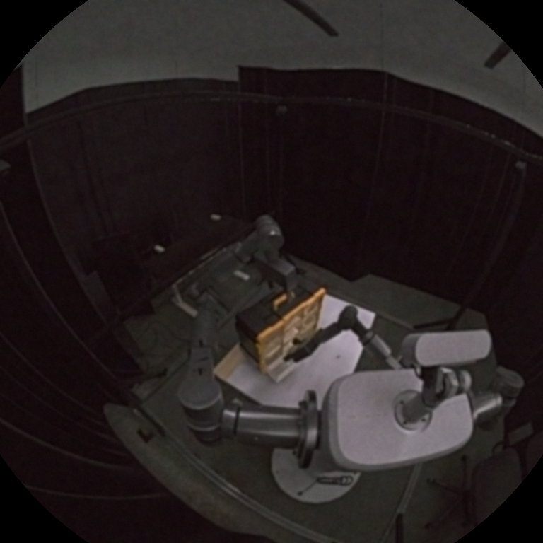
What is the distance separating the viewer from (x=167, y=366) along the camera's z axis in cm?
164.0

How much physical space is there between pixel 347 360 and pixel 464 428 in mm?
802

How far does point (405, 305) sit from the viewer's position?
2.171m

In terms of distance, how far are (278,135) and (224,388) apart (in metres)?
2.106

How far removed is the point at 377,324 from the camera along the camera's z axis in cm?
198.6

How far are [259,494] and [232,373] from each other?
901mm

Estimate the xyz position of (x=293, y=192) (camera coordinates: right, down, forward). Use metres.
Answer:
(0.241, -0.881, 2.412)

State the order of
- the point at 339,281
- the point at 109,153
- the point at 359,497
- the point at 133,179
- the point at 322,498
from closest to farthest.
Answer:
1. the point at 322,498
2. the point at 359,497
3. the point at 109,153
4. the point at 133,179
5. the point at 339,281

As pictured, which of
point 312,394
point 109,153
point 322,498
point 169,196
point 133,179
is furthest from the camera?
point 169,196

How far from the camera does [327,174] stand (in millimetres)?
2062

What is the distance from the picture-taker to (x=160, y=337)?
73.63 inches

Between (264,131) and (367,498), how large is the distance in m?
3.078

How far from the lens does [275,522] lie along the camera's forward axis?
0.739m

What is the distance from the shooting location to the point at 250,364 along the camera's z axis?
102.6 centimetres

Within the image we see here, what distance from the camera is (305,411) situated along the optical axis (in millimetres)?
361

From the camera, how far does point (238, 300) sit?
2.278 metres

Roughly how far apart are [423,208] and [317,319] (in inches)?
69.30

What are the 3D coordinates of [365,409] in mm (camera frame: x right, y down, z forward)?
(162, 238, 314)

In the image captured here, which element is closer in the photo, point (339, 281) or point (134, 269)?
point (134, 269)

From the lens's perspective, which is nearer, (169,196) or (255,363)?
(255,363)

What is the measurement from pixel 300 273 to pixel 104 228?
207.5 centimetres

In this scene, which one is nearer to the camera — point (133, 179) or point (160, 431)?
point (160, 431)

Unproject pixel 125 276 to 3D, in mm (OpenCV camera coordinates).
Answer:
(-1302, 47, 1723)
